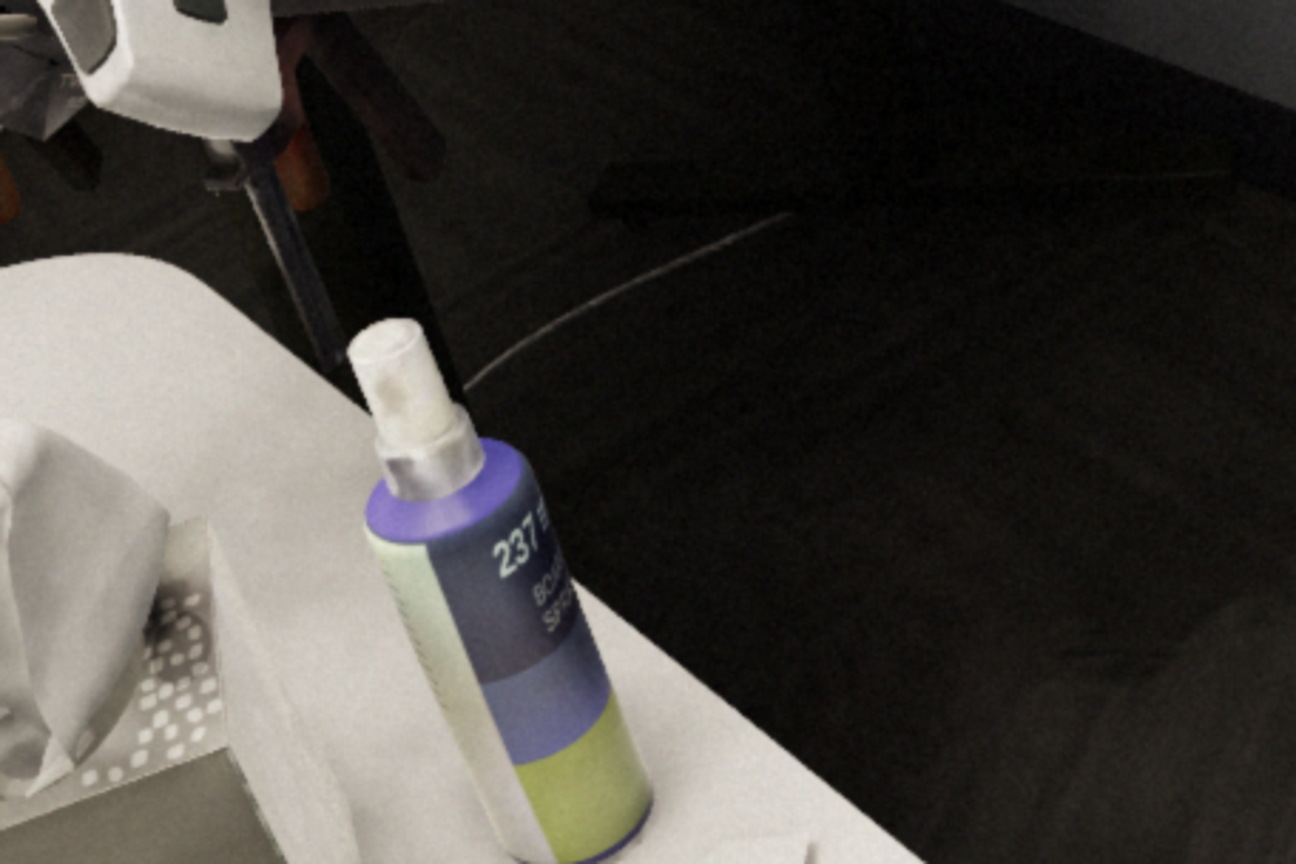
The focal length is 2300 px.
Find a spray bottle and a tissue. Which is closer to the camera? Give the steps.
Spray bottle: pixel (538, 788), depth ≈ 69.6 cm
Tissue: pixel (12, 612), depth ≈ 61.2 cm
Compare the depths: 61.2 < 69.6
Closer to the camera: tissue
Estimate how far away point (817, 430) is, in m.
2.017
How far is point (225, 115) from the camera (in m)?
0.687
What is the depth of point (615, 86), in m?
2.683
